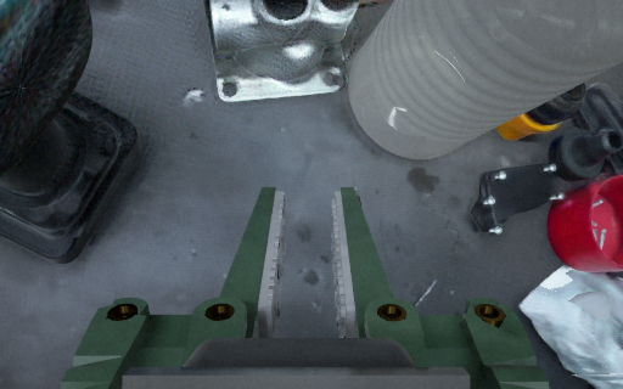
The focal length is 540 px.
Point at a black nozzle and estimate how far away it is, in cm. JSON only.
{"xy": [579, 158], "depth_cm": 31.3}
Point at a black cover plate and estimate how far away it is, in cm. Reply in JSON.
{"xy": [495, 185], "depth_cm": 31.3}
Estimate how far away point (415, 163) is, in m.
0.309
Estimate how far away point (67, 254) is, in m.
0.244
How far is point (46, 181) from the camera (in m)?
0.206
